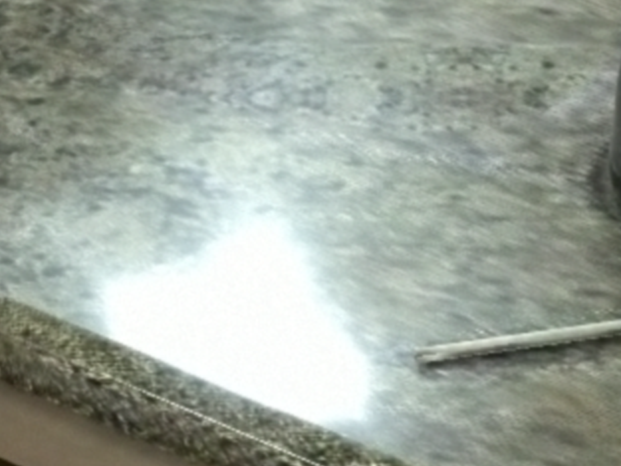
Q1. How far into the scene is the spot at column 443, row 336, counting from the camera? Tell me briefly.
A1. Depth: 228 cm.

Q2. what depth is the spot at column 455, row 357 at
Answer in a sentence.
A2. Its depth is about 226 cm.

Q3. How far into the scene is the spot at column 401, row 70, counting from the camera? Tell me briefly.
A3. Around 246 cm.

Q4. What distance is the spot at column 46, row 116 from the camera at? Tell me briefly.
A4. Somewhere near 244 cm.

Q5. Based on this photo, what's the distance between the spot at column 221, row 248 and the spot at column 592, row 30? Tell me briefly.
A5. 26 cm

Q6. What distance is the spot at column 14, row 147 from the camera at? Tell me briefly.
A6. Somewhere near 241 cm.

Q7. camera to the spot at column 592, row 30 distance pls
Answer in a sentence.
A7. I'd estimate 248 cm.

